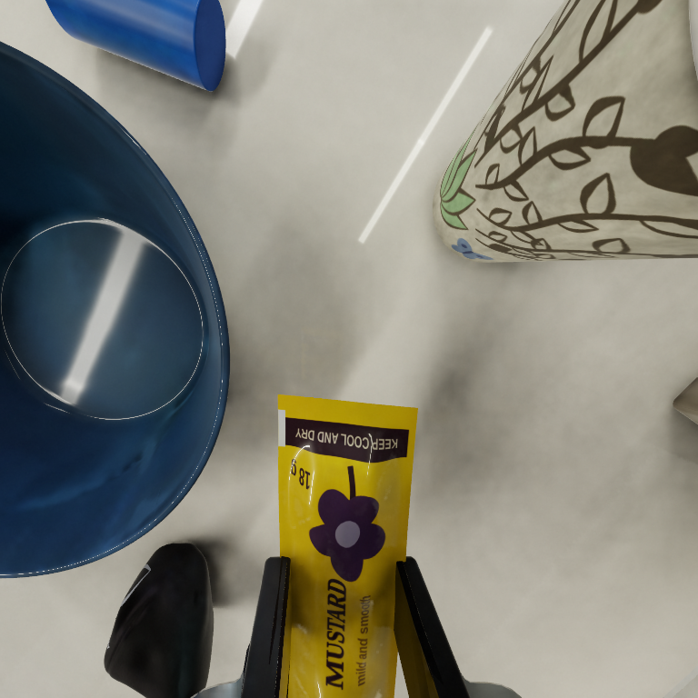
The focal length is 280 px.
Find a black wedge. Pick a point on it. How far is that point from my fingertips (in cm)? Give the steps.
Where the fingertips would meet: at (340, 583), depth ~ 8.3 cm
Black wedge: at (170, 586), depth ~ 14.6 cm
Forward = object depth - fingertip depth = 14.6 - 8.3 = 6.3 cm
Right of the fingertips ~ -8.2 cm
Down from the fingertips ~ 5.4 cm
Total distance = sqrt(forward**2 + right**2 + down**2) = sqrt(6.3**2 + (-8.2)**2 + 5.4**2) = 11.7 cm
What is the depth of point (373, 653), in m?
0.077
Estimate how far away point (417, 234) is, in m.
0.146
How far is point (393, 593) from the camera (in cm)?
7.8
